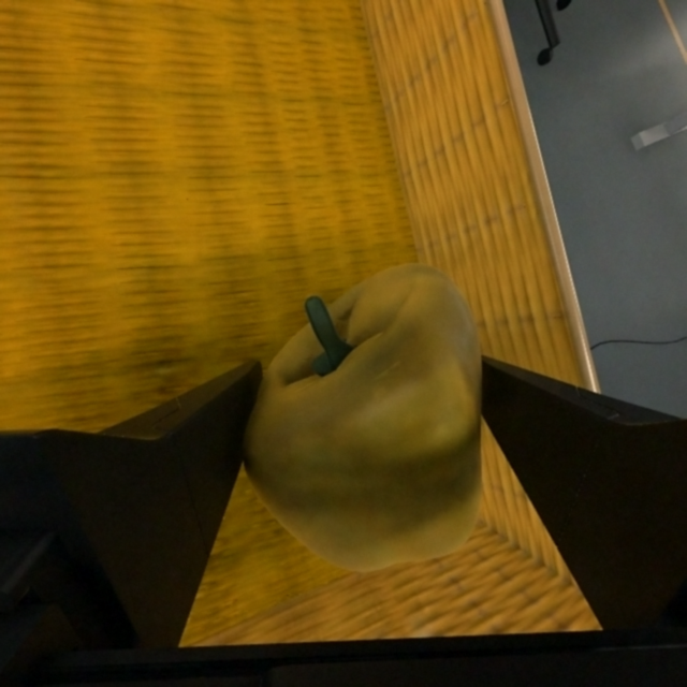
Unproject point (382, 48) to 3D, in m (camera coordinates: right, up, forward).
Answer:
(0.024, 0.178, 0.187)

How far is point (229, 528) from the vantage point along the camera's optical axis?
0.14 metres

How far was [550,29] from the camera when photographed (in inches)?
50.26

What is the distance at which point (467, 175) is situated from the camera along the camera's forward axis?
0.531 feet

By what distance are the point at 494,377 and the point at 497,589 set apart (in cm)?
12.3

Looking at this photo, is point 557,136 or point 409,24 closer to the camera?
point 409,24

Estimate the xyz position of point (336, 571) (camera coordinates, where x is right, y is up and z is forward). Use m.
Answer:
(-0.003, -0.113, 0.153)

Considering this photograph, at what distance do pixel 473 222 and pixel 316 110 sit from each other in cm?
11.1

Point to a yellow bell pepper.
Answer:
(349, 382)

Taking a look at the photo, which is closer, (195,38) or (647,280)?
(195,38)

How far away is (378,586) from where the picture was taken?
15.0cm

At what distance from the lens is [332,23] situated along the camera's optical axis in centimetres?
18.7

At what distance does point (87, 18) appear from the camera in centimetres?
14.7

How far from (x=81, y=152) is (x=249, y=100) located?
0.280 ft

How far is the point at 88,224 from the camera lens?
0.14 meters

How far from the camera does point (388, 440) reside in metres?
0.07

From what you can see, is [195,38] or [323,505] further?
[195,38]

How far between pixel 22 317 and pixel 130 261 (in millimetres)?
46
